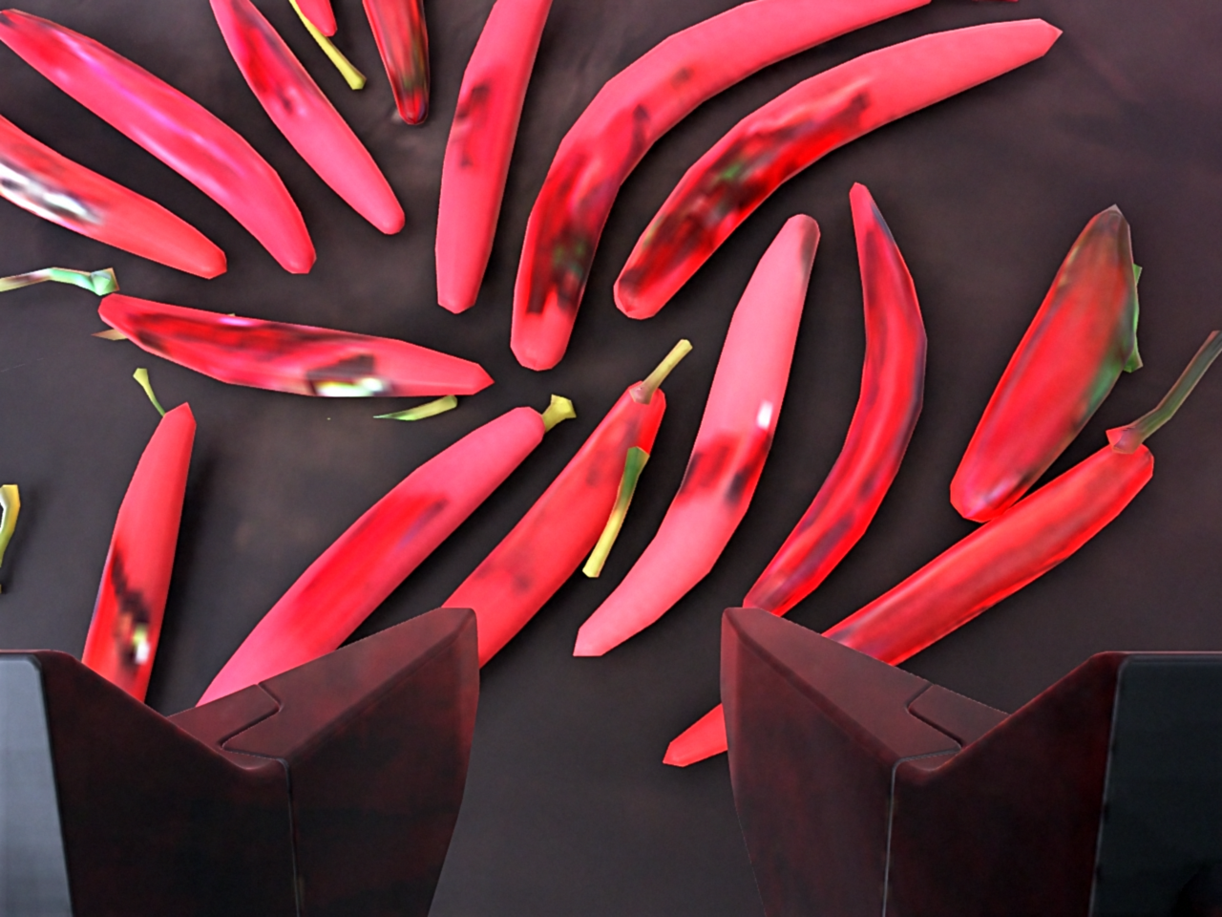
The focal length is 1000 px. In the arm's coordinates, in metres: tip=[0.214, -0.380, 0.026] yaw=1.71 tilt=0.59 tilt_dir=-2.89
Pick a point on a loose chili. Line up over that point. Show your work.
Loose chili: at (851, 474)
Where the gripper would land: (641, 739)
Error right in the picture ≈ 0.045 m
Error up in the picture ≈ 0.052 m
Picture right, in the arm's axes = (cos(yaw), sin(yaw)) = (cos(1.71), sin(1.71)) = (-0.139, 0.990)
Picture up, in the arm's axes = (-sin(yaw), cos(yaw)) = (-0.990, -0.139)
Move = error right × picture right + error up × picture up = 0.045 × (-0.139, 0.990) + 0.052 × (-0.990, -0.139) = (-0.058, 0.037) m
Target = tip + move = (0.214, -0.380) + (-0.058, 0.037) = (0.156, -0.343) m
Distance to move = √((-0.058)² + 0.037²) = 0.069 m
Lined up before the move (within 0.02 m)? 0.069 ≥ 0.02, so no
